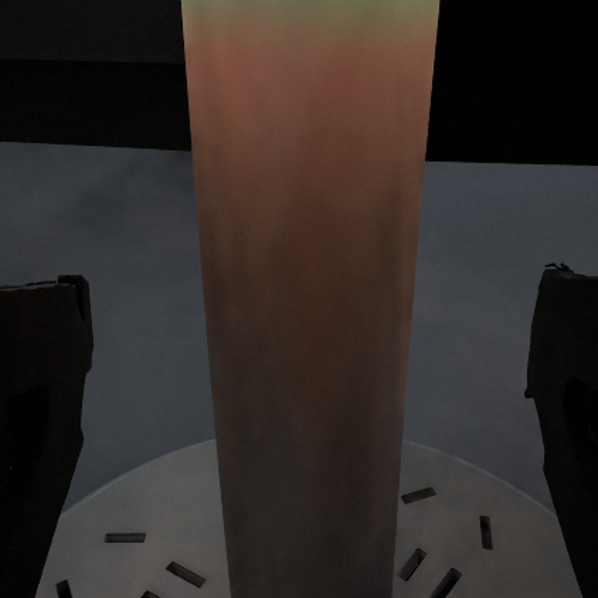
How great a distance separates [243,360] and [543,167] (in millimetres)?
382

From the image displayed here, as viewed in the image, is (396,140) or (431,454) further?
(431,454)

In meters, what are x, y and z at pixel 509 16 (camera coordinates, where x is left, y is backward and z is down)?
(-0.402, -1.194, -0.538)

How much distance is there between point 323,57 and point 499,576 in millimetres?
100

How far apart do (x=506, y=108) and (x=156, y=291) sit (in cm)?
118.0

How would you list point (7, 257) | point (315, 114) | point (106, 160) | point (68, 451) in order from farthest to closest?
point (106, 160) > point (7, 257) > point (68, 451) > point (315, 114)

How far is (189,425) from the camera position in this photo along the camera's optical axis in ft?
0.65

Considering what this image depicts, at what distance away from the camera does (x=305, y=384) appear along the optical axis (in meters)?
0.06

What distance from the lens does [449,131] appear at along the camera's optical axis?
4.465 feet

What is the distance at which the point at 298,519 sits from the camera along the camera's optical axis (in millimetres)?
72

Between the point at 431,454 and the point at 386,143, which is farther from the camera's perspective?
the point at 431,454

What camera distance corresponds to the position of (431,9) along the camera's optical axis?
5.2 centimetres

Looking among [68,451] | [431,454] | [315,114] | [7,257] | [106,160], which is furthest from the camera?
[106,160]

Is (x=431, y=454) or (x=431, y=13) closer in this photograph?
(x=431, y=13)

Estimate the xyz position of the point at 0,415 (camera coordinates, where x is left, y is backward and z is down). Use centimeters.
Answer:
(2.9, -6.6, 1.1)

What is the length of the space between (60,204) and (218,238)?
31.1cm

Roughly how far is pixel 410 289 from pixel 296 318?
0.01 m

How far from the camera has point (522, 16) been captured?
119.9cm

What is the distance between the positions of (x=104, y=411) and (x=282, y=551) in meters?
0.14

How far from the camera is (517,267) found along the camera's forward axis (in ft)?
0.93

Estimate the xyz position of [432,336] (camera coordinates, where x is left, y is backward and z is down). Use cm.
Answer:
(-4.8, -23.8, 1.3)

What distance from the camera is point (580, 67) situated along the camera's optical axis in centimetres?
122.3

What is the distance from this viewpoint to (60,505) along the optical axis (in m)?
0.07
